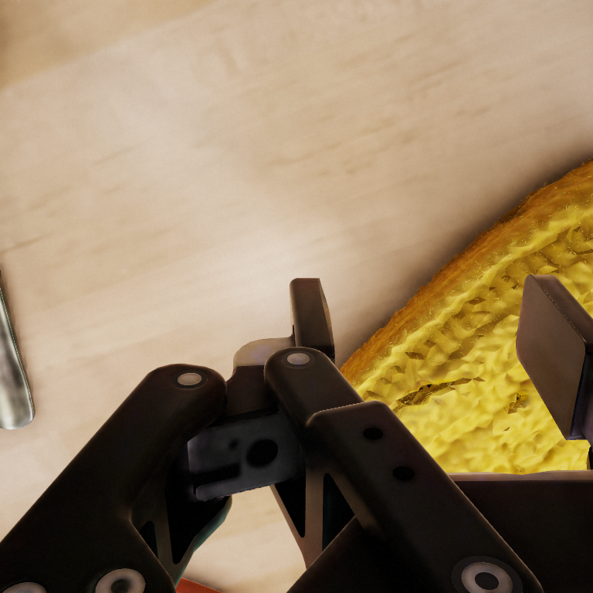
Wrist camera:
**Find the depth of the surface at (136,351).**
From the lens, the surface at (136,351) is about 284 millimeters away.

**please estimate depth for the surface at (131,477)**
The range from the camera to the surface at (131,477) is 92 millimeters.

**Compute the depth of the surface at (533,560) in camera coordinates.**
The camera sees the surface at (533,560) at a depth of 82 millimeters.

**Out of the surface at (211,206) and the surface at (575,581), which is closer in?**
Of the surface at (211,206) and the surface at (575,581), the camera is closer to the surface at (575,581).

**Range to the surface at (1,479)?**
The camera sees the surface at (1,479) at a depth of 308 millimeters.

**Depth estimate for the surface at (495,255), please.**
From where the picture was taken, the surface at (495,255) is about 236 millimeters away.

